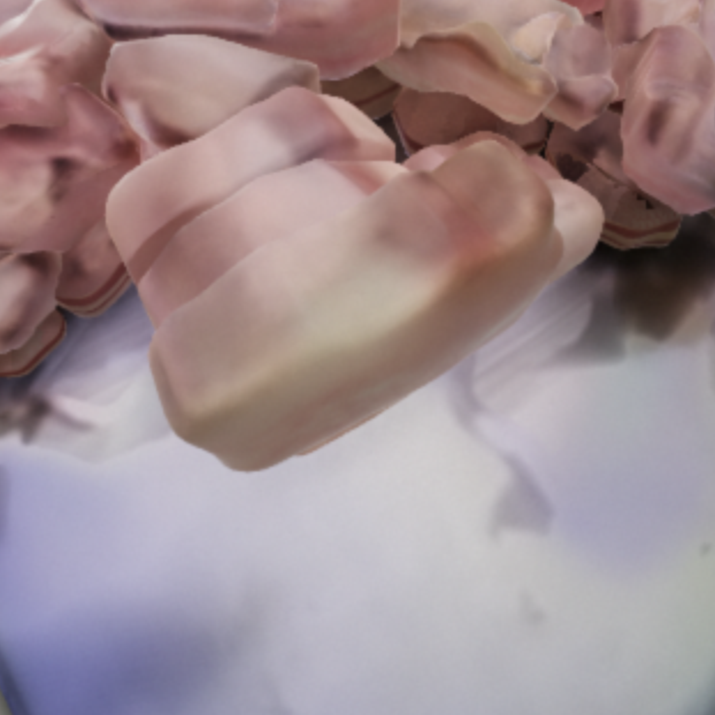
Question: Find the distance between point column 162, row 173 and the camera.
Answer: around 85 millimetres

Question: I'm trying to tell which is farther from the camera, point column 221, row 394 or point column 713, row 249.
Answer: point column 713, row 249

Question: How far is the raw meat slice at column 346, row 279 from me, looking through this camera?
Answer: around 68 millimetres

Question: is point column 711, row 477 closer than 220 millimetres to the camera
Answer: yes

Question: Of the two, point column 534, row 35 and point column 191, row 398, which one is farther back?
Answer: point column 534, row 35

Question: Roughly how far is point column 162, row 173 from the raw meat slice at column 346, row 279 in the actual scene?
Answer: around 42 millimetres

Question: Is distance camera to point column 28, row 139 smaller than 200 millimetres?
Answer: yes

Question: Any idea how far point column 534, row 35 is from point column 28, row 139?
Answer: around 131 millimetres

